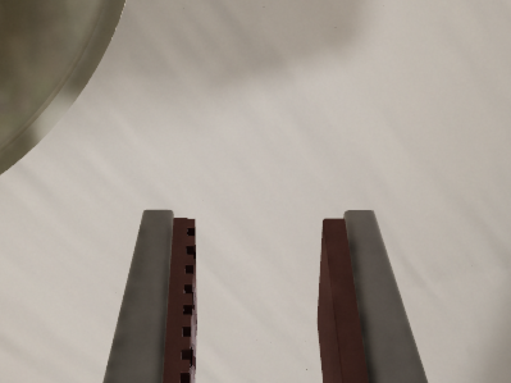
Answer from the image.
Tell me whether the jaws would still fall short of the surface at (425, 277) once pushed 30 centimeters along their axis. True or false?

False.

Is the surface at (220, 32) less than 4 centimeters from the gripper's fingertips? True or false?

False.

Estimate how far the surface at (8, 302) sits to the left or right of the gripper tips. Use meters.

Left 0.051 meters.

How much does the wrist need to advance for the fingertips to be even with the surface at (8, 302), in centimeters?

6.2 centimeters.

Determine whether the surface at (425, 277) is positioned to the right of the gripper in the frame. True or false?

True.

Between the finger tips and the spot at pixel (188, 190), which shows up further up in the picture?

The spot at pixel (188, 190).

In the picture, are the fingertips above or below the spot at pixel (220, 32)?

Below.

